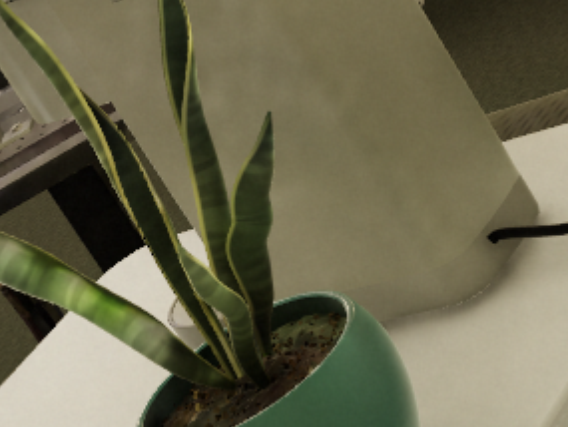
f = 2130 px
Q1. The spot at (553, 208) is how far from the camera, in meters?
A1. I'd estimate 1.32 meters.

Q2. Taking 0.6 meters as the threshold, is the spot at (331, 270) beyond it from the camera?
A2. Yes.

Q3. Is the camera closer to the spot at (238, 322) than to the spot at (140, 270)?
A3. Yes.

Q4. Guess how far the spot at (120, 208) is from the lens. Answer in meters.
A4. Somewhere near 2.39 meters.

